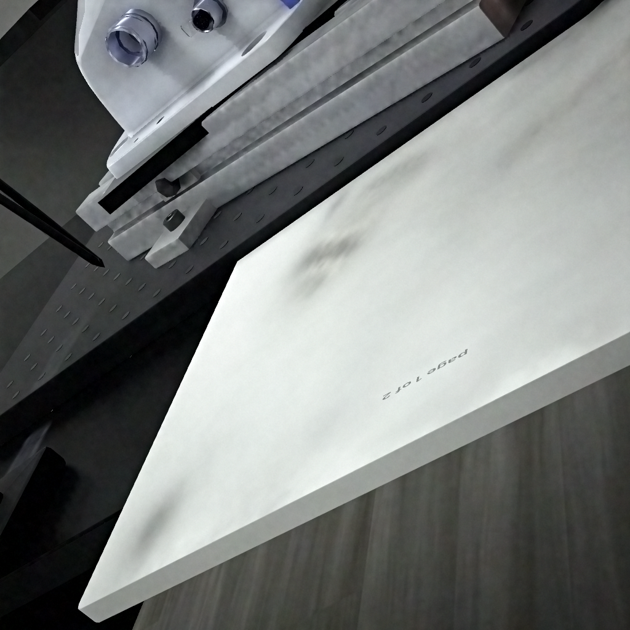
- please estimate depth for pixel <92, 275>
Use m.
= 0.702
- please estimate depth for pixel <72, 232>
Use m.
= 1.022
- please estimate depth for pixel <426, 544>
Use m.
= 1.591
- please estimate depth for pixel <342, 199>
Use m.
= 0.455
